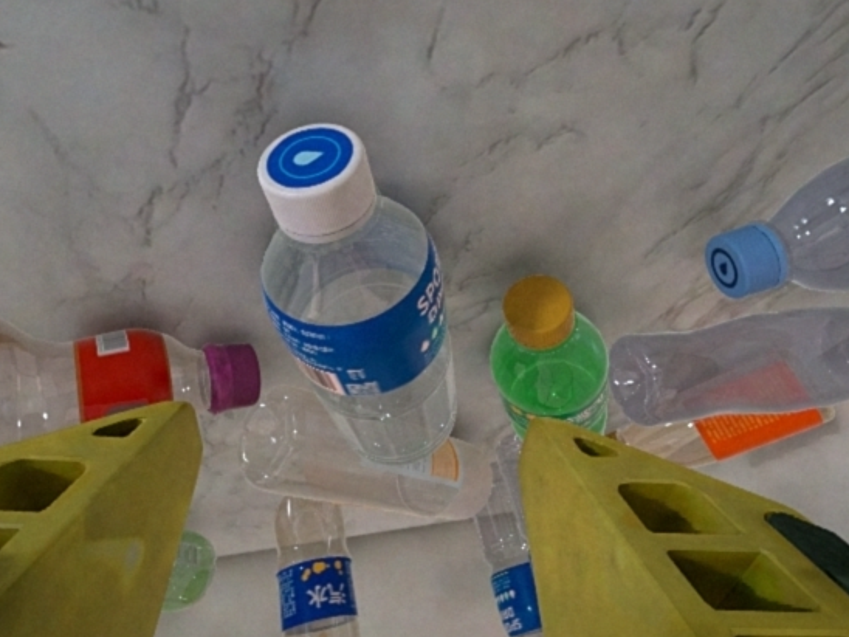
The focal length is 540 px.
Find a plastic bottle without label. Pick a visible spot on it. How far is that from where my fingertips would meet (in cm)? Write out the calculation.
Where the fingertips would meet: pixel (355, 435), depth ≈ 9.4 cm
Plastic bottle without label: pixel (653, 394), depth ≈ 30.4 cm
Ahead = object depth - fingertip depth = 30.4 - 9.4 = 21.0 cm
Right of the fingertips ≈ 15.2 cm
Down from the fingertips ≈ 2.9 cm
Total distance = sqrt(ahead^2 + right^2 + down^2) = sqrt(21.0^2 + 15.2^2 + 2.9^2) = 26.1 cm
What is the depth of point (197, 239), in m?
0.206
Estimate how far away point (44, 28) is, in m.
0.139
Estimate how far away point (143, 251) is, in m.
0.205
